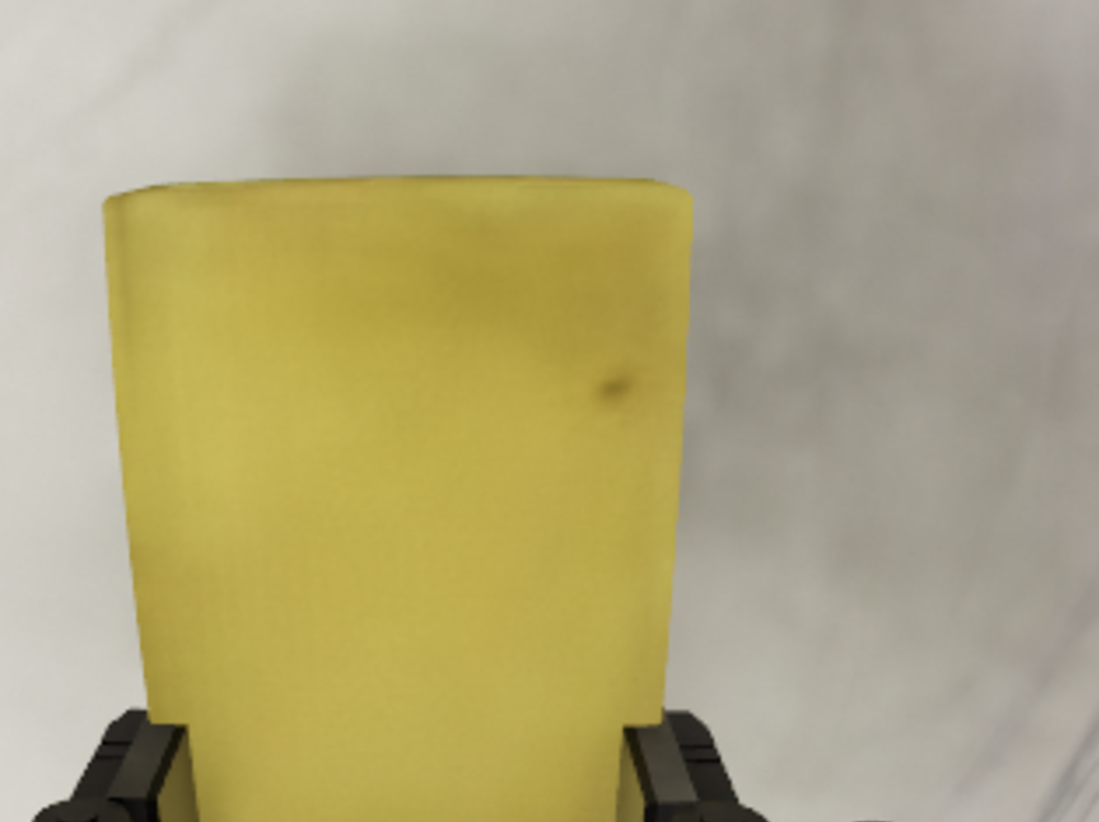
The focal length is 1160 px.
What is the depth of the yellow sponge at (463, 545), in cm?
14.7
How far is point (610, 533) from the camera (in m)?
0.144
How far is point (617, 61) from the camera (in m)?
0.187
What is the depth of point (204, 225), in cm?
13.1
